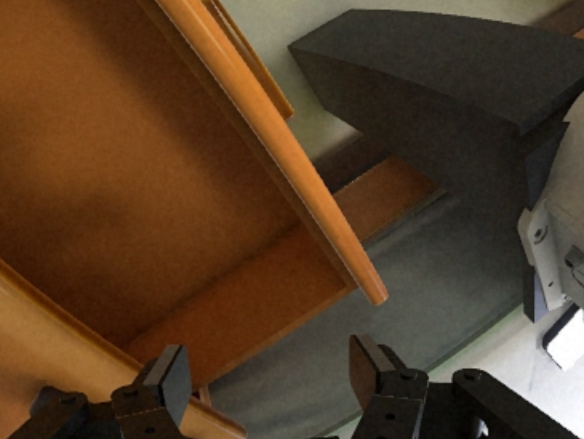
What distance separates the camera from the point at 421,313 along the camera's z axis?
1.347 ft

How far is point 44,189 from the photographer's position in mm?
338

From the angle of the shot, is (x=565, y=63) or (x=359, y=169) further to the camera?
(x=359, y=169)

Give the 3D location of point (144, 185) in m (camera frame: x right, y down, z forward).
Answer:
(-0.147, -0.036, 0.374)

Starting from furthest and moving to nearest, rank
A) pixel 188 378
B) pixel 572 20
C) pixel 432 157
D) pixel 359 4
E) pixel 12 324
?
pixel 572 20, pixel 359 4, pixel 432 157, pixel 12 324, pixel 188 378

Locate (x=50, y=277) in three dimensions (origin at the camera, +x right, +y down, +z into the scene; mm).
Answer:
(-275, 62, 383)

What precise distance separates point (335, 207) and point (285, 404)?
260 mm

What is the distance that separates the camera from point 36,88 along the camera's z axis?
0.959 ft

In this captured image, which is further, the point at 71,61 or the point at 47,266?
the point at 47,266

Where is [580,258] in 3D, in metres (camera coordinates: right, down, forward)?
(0.206, 0.023, 0.226)

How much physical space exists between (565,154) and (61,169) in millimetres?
423

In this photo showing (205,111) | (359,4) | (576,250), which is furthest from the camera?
(359,4)

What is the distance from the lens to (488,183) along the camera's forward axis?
30.7 cm

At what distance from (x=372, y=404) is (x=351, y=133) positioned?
717 mm

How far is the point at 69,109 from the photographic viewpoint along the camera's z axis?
313 mm

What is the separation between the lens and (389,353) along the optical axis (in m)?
0.132

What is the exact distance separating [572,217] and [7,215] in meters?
0.495

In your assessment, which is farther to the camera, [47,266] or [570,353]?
[570,353]

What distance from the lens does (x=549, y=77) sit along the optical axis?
23.6 centimetres

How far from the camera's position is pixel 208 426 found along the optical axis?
0.990 feet

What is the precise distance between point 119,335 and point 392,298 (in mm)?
344

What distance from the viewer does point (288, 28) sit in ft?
2.043

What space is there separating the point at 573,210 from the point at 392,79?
21.3 cm
